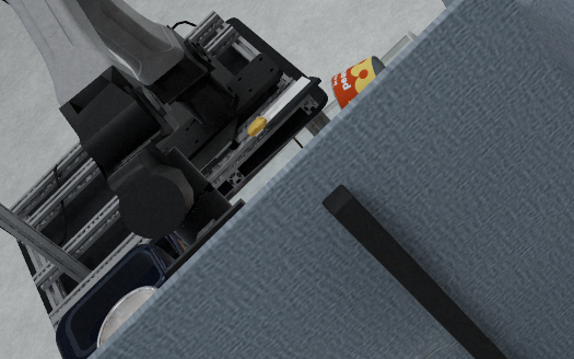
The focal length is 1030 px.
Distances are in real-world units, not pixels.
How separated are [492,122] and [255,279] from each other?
22.6cm

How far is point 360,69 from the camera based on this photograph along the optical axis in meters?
1.204

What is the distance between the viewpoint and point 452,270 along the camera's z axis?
87.2 centimetres

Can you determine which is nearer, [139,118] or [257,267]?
[257,267]

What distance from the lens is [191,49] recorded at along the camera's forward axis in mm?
1315

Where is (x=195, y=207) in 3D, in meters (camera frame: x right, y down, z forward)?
(-0.085, 0.026, 0.966)

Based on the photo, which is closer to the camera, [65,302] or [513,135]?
[513,135]

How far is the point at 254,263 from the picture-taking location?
30.75 inches

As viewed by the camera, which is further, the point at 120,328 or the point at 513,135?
the point at 513,135

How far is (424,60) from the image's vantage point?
76.3 cm

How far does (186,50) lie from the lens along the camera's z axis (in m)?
1.310

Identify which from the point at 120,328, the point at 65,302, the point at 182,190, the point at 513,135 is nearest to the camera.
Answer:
the point at 120,328

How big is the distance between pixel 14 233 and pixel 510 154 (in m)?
0.777

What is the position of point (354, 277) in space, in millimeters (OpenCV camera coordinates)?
(55, 79, 830)

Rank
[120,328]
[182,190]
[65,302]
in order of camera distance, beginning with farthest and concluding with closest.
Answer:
[65,302]
[182,190]
[120,328]

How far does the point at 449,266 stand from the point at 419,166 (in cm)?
11.0

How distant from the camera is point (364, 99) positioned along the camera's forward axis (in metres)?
0.756

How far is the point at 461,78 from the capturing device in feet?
2.574

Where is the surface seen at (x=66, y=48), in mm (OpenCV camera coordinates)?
(-206, -122, 975)

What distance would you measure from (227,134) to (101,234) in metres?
0.254

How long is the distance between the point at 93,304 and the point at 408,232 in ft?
1.936

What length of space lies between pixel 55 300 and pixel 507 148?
83.3 cm

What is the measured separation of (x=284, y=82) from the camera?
57.23 inches
